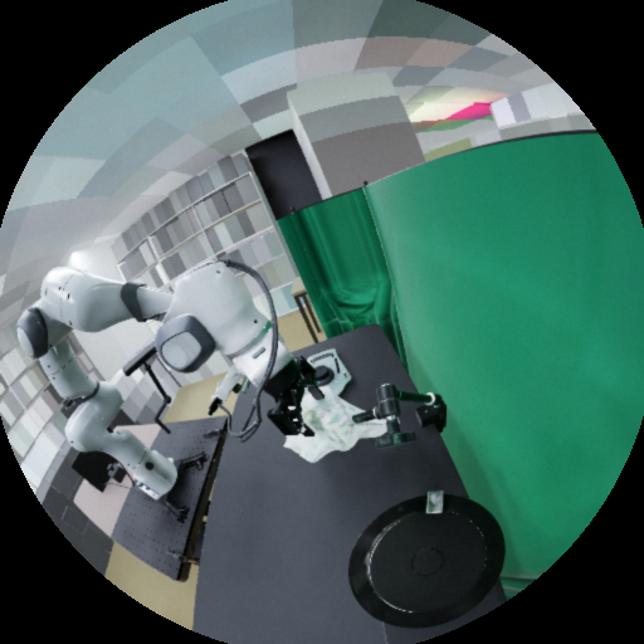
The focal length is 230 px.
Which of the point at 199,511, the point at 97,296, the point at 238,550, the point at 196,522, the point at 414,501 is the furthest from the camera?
the point at 199,511

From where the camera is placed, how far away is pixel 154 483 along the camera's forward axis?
475 mm

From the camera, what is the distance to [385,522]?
158 millimetres

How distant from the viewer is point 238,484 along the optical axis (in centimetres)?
54.2

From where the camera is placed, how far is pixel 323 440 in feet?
1.385

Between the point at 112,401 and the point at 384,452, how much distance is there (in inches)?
30.90

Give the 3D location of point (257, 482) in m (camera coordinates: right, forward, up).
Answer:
(-0.187, 0.538, -0.464)

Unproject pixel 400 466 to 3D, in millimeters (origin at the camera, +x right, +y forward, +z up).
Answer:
(188, 457, -345)

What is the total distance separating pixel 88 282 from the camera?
0.244 meters

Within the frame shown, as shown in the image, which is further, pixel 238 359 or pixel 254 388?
pixel 254 388

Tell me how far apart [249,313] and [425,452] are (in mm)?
504

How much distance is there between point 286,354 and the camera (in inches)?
11.45

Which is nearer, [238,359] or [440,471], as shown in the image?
[238,359]

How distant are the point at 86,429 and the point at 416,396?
847 mm

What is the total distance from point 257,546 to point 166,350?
517mm

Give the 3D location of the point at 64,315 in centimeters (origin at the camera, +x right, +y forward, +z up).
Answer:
(-44.2, 21.7, 1.2)

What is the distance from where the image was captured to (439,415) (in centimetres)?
50.7

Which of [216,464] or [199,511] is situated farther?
[216,464]

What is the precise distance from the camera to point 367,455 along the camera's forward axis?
517 millimetres

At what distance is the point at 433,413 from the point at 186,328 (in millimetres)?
567

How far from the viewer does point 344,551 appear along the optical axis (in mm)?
313

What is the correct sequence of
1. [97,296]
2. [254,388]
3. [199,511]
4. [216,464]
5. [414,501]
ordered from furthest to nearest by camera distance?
1. [254,388]
2. [216,464]
3. [199,511]
4. [97,296]
5. [414,501]

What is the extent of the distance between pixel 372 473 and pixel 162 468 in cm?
66.2
